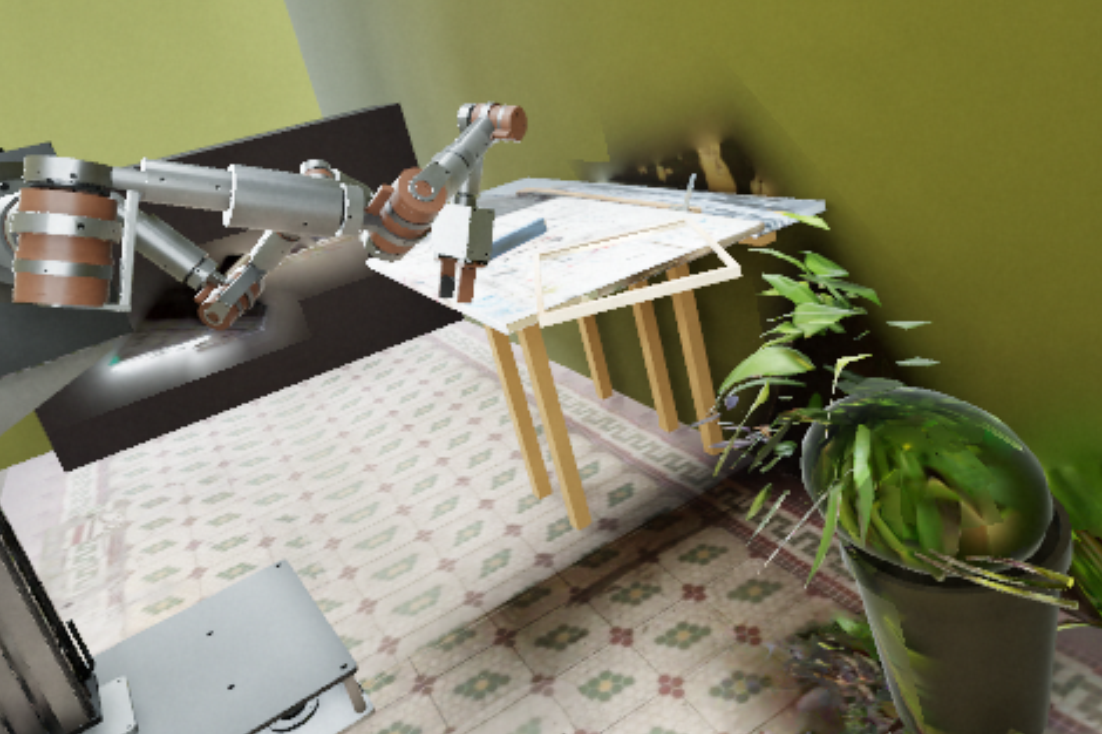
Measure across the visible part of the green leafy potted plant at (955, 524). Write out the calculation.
Real size ≈ 35.8 cm
Edges: (858, 590), (1042, 466)
Apparent size = √((1042 − 858)² + (590 − 466)²) = 222 px
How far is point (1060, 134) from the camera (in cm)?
134.1
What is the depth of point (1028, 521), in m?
1.174
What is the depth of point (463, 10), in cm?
306.5
